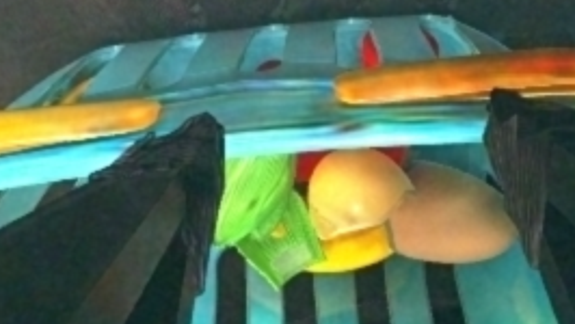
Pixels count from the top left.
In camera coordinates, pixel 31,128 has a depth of 23 centimeters.
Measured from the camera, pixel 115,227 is 10 centimeters away.
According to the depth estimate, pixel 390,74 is 23 centimeters from the camera.
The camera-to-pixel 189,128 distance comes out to 14 centimeters.
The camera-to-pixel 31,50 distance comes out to 35 centimeters.
